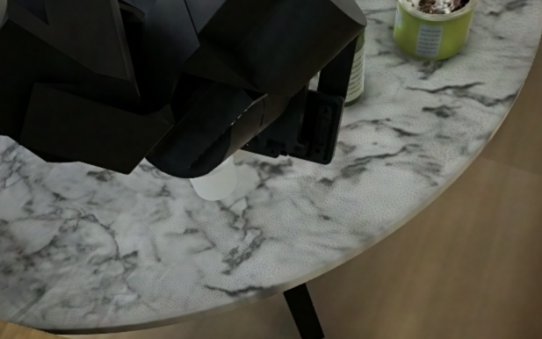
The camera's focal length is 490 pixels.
[INFO] range to the point at x=278, y=252: 44.6 cm.
[INFO] range to the point at x=509, y=153: 131.6 cm.
[INFO] range to the point at x=15, y=136: 19.0 cm.
[INFO] range to the point at x=404, y=328: 110.9 cm.
